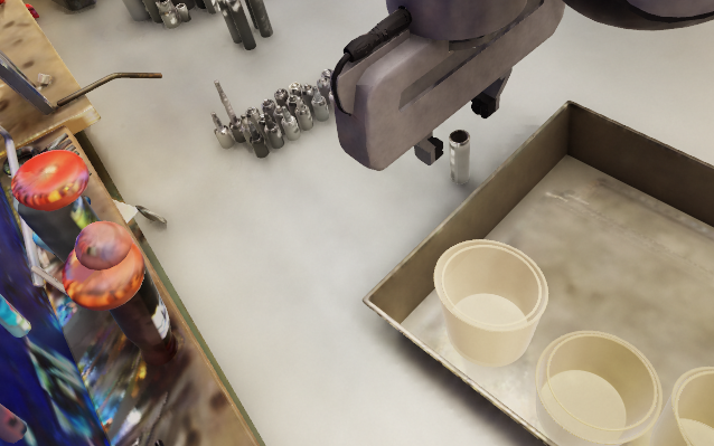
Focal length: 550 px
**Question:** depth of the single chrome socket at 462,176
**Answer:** 46.4 centimeters

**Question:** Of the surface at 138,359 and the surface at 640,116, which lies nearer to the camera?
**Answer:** the surface at 138,359

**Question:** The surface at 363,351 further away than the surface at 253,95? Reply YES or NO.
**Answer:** NO

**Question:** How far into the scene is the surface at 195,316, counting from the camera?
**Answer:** 43.8 centimeters

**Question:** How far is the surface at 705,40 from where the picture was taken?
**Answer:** 53.0 centimeters

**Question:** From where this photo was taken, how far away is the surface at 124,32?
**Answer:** 70.6 centimeters

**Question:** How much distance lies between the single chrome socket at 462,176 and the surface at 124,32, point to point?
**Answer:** 50.0 centimeters

